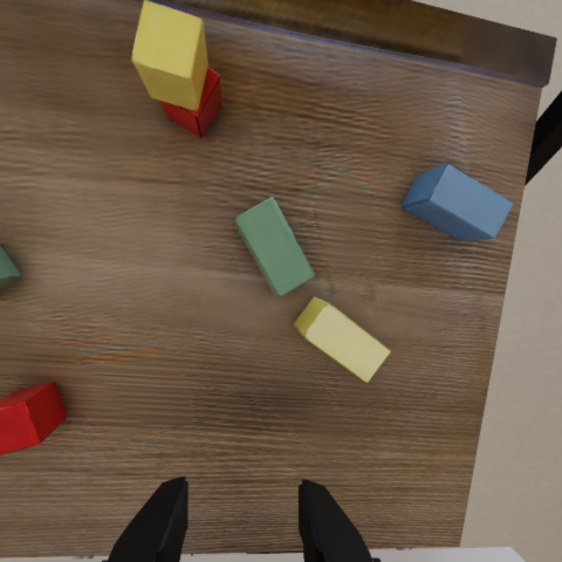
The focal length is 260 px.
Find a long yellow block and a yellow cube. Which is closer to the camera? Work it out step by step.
Long yellow block: at (365, 361), depth ≈ 18.4 cm
Yellow cube: at (180, 59), depth ≈ 12.7 cm
Depths: 12.7 < 18.4
Closer: yellow cube
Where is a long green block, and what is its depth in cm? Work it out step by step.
Location: (279, 271)
Endpoints: (251, 207), (297, 287)
Size in the image = √((297 − 251)² + (287 − 207)²) = 92 px
True size ≈ 6.0 cm
Depth = focal length × true size ÷ size in the image = 260 × 6.0 ÷ 92 = 17.0 cm
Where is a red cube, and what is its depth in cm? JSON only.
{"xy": [203, 123], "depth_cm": 17.2}
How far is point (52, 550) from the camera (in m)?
0.201
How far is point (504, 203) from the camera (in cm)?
18.5
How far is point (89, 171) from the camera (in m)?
0.182
